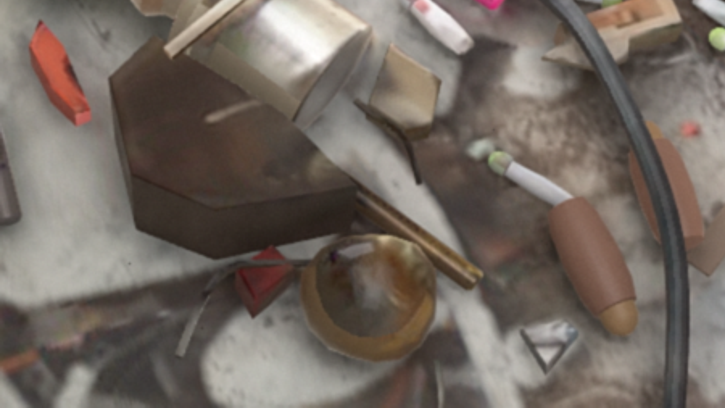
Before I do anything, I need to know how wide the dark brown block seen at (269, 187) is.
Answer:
around 42 mm
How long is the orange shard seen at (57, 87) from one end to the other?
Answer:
around 26 mm
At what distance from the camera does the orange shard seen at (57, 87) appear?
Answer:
around 447 mm
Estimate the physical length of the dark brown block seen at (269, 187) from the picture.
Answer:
around 60 mm
